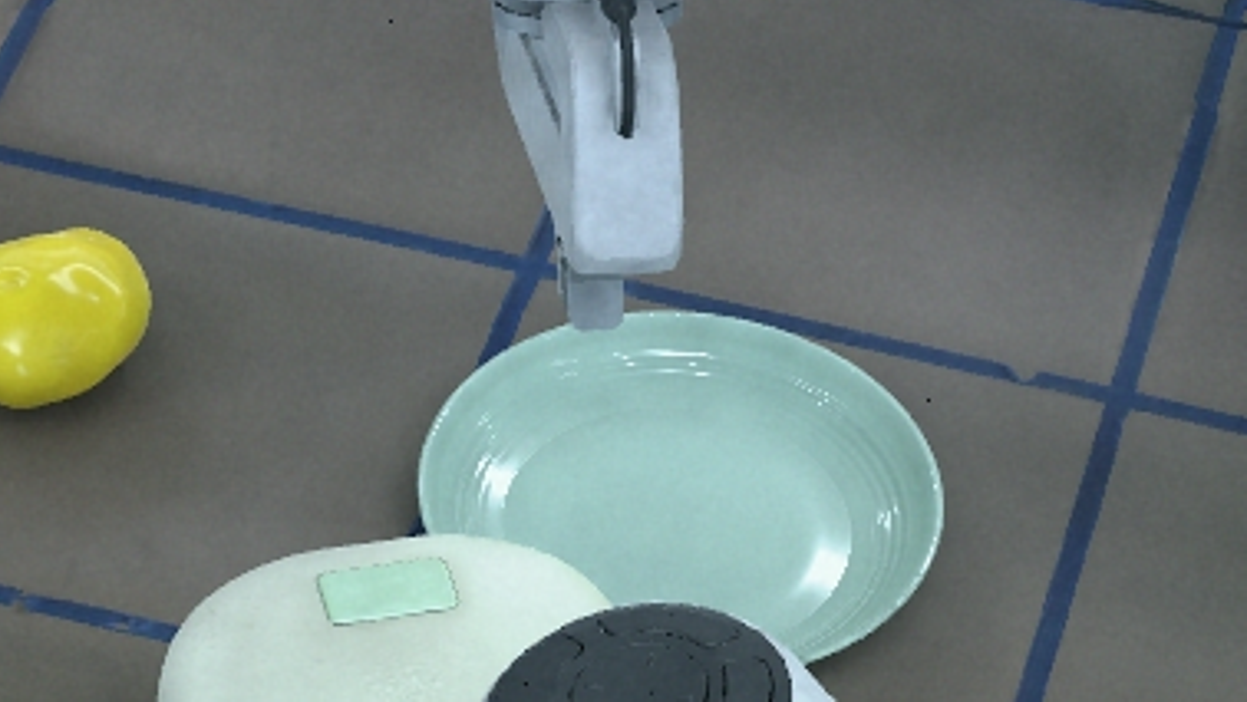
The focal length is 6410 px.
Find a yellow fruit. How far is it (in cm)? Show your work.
Position in the image: (8, 351)
Endpoints: (22, 237), (62, 398)
Apparent size = √((62 − 22)² + (398 − 237)²) = 166 px
Actual size ≈ 6.5 cm
Distance = focal length × actual size / apparent size = 6410 × 6.5 / 166 = 251.0 cm
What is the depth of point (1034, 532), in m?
2.449
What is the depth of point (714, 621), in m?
1.470
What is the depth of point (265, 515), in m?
2.442
